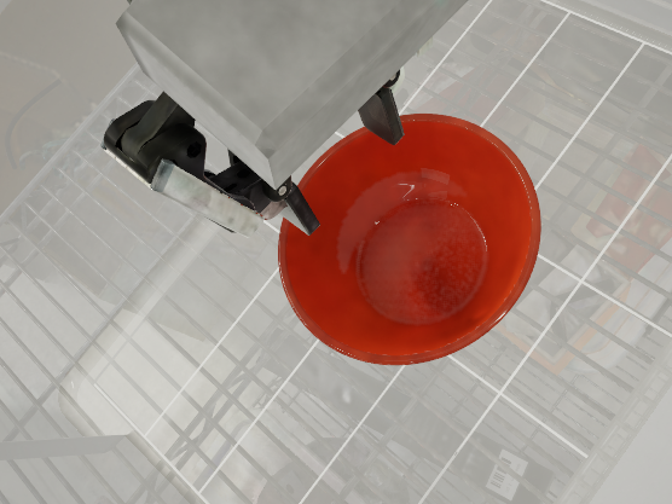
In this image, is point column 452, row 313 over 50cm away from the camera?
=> no
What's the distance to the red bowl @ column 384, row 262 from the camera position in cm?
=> approx. 44.4cm
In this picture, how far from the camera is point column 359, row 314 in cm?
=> approx. 42.5cm
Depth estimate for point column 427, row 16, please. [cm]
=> approx. 12.5cm
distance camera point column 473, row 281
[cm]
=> approx. 41.8cm
